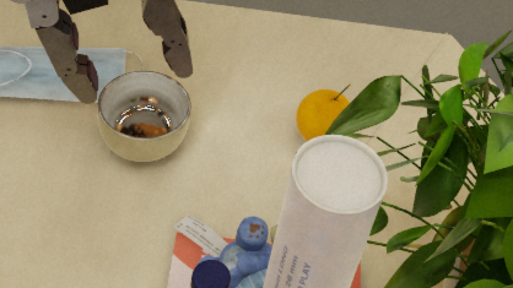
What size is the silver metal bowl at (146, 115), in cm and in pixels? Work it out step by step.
Real size ~ 10.8 cm
Edges: (97, 116), (190, 116)
Apparent size = 190 - 97 = 93 px
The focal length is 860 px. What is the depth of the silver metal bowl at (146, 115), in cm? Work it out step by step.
Distance from the camera = focal length * real size / apparent size = 860 * 10.8 / 93 = 99.9 cm
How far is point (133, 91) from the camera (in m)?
1.084
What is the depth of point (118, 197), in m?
1.009
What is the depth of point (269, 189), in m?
1.053
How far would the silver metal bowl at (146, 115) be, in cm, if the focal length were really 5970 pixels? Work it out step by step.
Distance from the camera = focal length * real size / apparent size = 5970 * 10.8 / 93 = 693.3 cm
